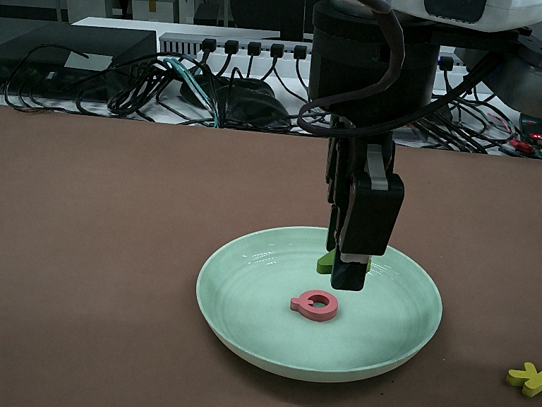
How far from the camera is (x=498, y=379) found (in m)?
0.461

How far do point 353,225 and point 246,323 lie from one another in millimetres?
178

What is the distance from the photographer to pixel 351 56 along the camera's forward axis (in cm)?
33.9

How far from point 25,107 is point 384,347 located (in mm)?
690

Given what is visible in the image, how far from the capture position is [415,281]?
1.767 feet

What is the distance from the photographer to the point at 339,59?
0.345 metres

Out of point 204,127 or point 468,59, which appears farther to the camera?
point 204,127

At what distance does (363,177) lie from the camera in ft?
1.136

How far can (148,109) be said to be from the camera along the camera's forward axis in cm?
100.2

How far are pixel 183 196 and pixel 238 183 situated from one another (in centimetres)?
7.3

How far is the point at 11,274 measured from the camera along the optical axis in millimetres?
556

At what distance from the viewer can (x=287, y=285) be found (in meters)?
0.548

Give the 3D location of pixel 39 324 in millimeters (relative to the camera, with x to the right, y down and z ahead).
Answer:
(-186, 97, 495)

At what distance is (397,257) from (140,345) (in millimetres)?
238

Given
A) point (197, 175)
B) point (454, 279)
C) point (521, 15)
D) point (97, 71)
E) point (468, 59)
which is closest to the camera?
point (521, 15)

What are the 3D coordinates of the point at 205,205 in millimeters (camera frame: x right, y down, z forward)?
(-73, 2, 688)

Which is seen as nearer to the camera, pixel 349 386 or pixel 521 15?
pixel 521 15

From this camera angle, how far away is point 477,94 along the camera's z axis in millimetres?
1147

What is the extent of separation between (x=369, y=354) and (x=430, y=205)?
0.281m

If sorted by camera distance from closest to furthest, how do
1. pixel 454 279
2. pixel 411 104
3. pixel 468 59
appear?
pixel 411 104
pixel 468 59
pixel 454 279

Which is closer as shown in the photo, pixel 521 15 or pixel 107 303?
pixel 521 15

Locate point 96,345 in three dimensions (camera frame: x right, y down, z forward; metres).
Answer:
(-0.134, 0.109, 0.476)

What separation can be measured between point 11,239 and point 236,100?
457mm
